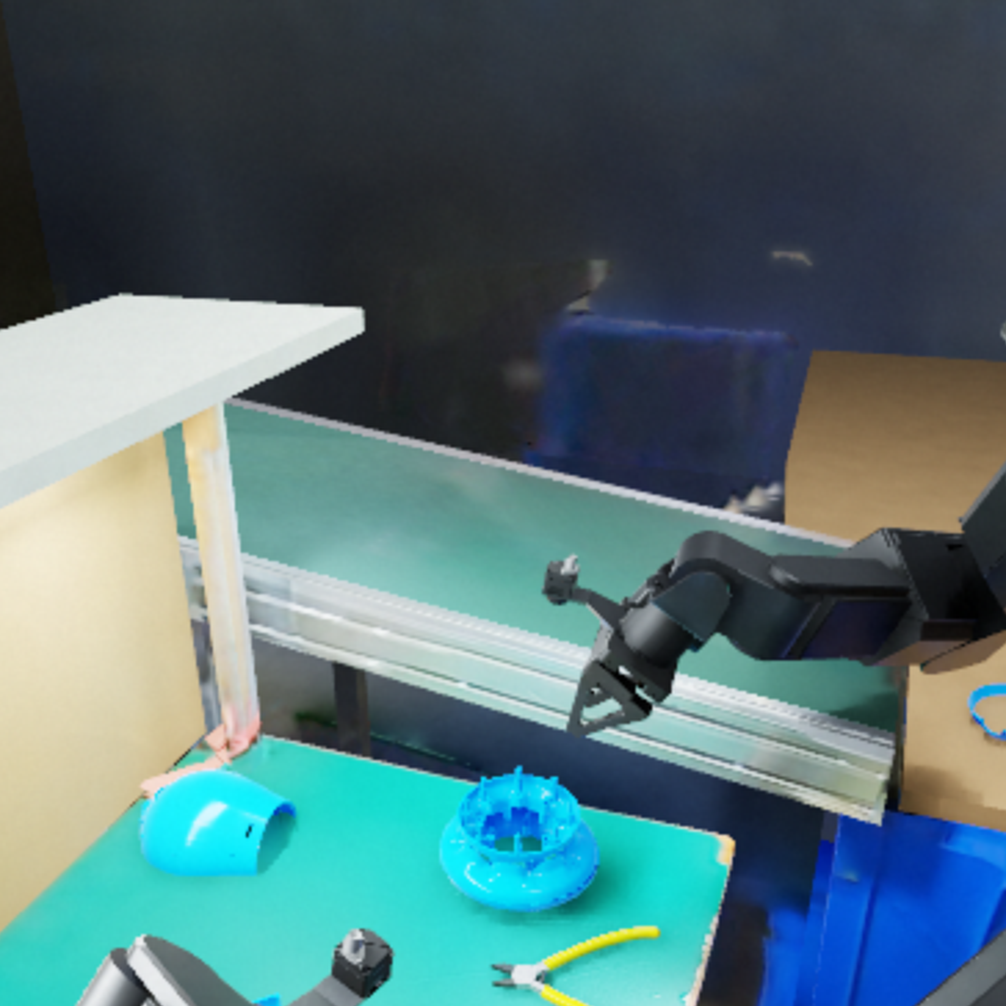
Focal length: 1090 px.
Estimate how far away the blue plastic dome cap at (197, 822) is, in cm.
108.1
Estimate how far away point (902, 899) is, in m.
1.168
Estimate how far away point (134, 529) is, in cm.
107.0
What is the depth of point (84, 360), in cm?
81.2
